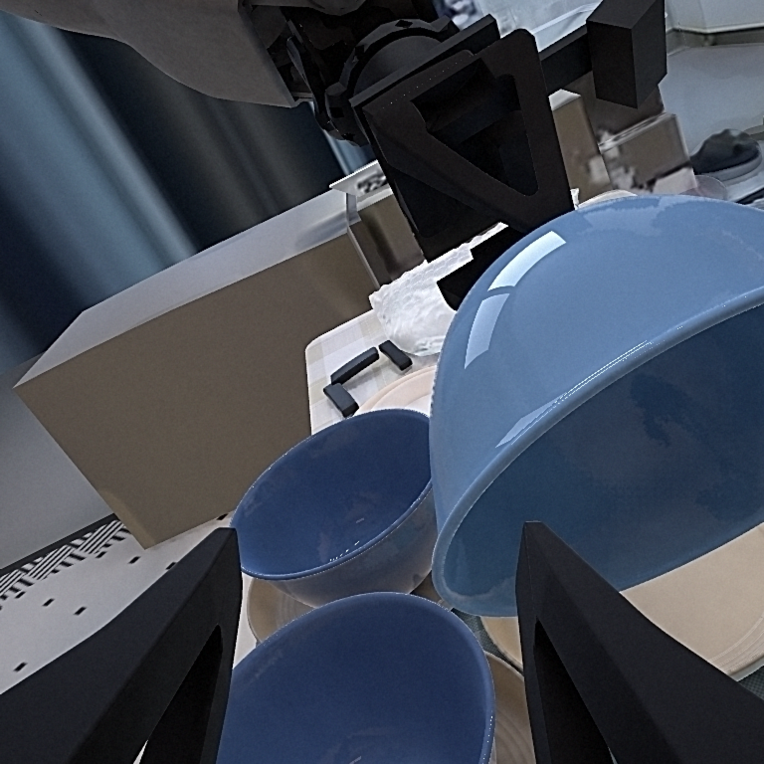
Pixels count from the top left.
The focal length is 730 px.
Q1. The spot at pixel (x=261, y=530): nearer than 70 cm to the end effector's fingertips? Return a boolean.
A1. true

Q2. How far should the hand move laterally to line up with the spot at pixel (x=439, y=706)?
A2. That's 2.9 cm to the right.

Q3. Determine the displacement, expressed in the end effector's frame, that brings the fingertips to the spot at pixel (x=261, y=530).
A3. The fingertips will meet the spot at pixel (x=261, y=530) after a gripper-frame move of 9.4 cm to the left, 28.8 cm down and 32.8 cm forward.

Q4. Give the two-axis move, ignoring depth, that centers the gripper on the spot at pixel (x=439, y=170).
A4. It needs 1.8 cm to the right and 1.6 cm up.

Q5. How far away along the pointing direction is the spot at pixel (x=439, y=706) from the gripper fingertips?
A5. Something like 16.4 cm.

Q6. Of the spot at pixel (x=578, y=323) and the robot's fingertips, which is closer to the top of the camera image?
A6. The spot at pixel (x=578, y=323) is closer to the top edge than the robot's fingertips.

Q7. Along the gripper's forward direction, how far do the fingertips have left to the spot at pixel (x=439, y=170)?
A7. 17.6 cm ahead.

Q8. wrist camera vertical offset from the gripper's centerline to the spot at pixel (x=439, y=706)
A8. Moving 26.5 cm down aligns it.

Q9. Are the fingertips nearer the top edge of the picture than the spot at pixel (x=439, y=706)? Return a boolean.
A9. True.

